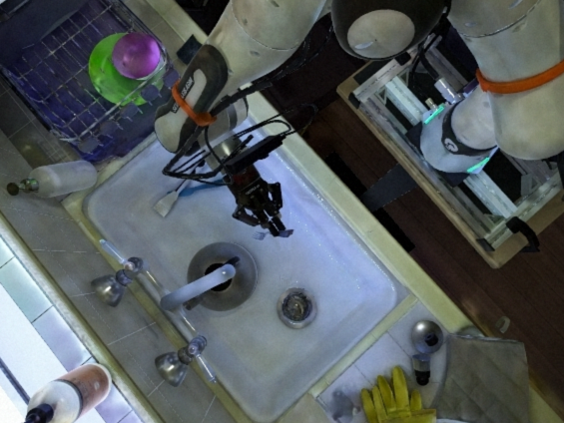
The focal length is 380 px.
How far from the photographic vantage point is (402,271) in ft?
3.022

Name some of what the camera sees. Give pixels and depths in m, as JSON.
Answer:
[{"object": "soap bottle", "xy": [94, 381], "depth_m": 0.585}, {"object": "pink bowl", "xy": [135, 51], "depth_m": 0.911}, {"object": "yellow gloves", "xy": [402, 420], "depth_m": 0.850}, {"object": "quilted cloth", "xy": [477, 377], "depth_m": 0.866}]

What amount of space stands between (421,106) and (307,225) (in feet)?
1.468

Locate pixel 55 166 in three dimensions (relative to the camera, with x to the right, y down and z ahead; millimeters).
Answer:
(-500, -101, 842)

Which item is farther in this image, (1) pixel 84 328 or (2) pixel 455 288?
(2) pixel 455 288

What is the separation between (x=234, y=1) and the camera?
0.471 metres

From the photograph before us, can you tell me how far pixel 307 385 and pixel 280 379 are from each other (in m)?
0.162

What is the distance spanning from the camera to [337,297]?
109.7cm

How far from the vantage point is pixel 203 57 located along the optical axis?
0.517 metres

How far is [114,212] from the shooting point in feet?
3.483

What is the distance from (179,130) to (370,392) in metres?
0.714

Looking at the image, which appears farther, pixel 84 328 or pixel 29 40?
pixel 29 40

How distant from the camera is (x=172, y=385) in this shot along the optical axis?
75.6 centimetres

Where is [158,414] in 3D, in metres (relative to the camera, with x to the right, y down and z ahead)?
(-0.207, 0.340, 0.649)

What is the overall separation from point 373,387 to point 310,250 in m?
0.393

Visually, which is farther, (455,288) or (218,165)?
(455,288)

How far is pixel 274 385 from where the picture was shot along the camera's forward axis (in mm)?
1045

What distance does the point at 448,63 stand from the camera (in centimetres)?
94.6
